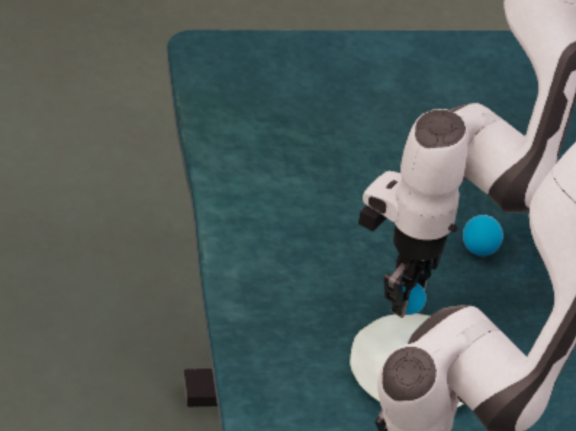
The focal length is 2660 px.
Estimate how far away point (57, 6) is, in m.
5.481
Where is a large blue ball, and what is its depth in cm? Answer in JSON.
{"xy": [480, 234], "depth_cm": 403.0}
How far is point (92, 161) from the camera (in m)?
5.165
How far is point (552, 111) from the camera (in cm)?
362.4
